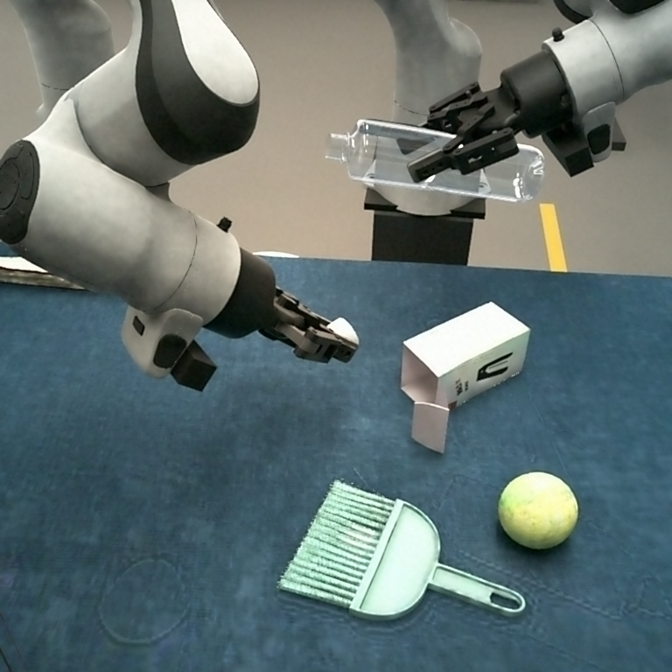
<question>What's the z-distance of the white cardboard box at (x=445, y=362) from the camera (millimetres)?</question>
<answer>801 millimetres.</answer>
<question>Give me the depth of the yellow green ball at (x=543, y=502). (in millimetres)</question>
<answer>669 millimetres.</answer>
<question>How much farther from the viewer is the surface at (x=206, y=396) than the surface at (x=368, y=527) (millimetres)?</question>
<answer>128 millimetres.</answer>
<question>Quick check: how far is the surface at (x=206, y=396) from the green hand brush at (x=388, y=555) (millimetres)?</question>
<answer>268 millimetres.</answer>
